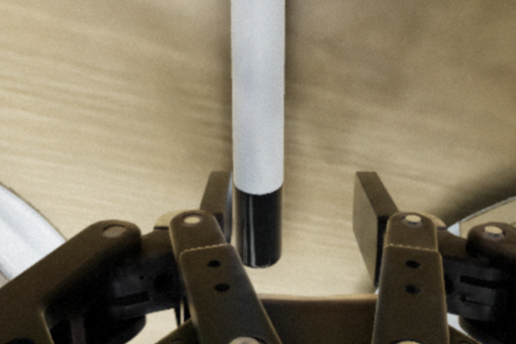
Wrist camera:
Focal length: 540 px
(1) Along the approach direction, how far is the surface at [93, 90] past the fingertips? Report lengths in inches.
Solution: 0.6in
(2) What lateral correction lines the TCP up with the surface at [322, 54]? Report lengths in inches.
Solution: 0.4in right
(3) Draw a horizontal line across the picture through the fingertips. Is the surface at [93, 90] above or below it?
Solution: above
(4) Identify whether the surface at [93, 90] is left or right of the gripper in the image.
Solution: left
